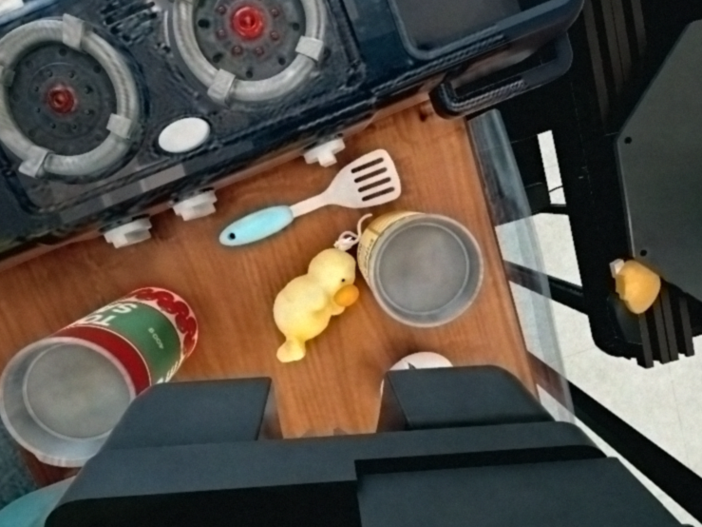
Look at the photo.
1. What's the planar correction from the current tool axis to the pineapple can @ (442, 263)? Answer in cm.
You'd move 7.2 centimetres to the right and 5.9 centimetres up.
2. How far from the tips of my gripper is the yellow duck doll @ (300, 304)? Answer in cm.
About 7.2 centimetres from the yellow duck doll.
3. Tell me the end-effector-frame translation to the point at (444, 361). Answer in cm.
The TCP reaches the point at (444, 361) after a tool-frame translation of 8.6 centimetres to the right, 1.9 centimetres down and 6.8 centimetres forward.
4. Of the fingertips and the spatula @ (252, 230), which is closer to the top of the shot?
The spatula @ (252, 230) is closer to the top edge than the fingertips.
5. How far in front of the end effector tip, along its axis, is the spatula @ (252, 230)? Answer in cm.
The spatula is 10.1 centimetres ahead.
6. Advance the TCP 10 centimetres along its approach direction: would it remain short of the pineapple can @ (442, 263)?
no
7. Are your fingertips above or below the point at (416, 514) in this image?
The fingertips appear above the point at (416, 514) in the image.
